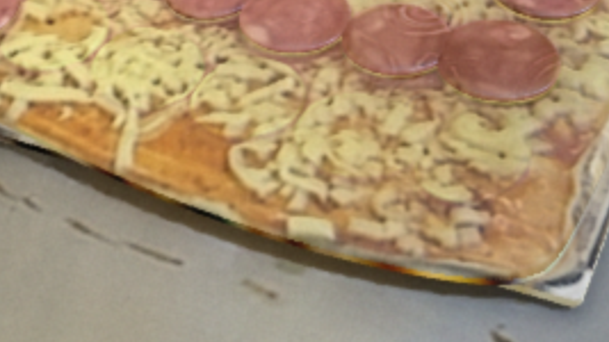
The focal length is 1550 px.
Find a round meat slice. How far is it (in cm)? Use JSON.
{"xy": [327, 19], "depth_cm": 50.1}
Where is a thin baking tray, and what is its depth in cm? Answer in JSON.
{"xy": [573, 263], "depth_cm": 43.4}
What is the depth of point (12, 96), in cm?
49.0
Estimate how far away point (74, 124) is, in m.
0.481
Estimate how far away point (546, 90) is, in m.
0.472
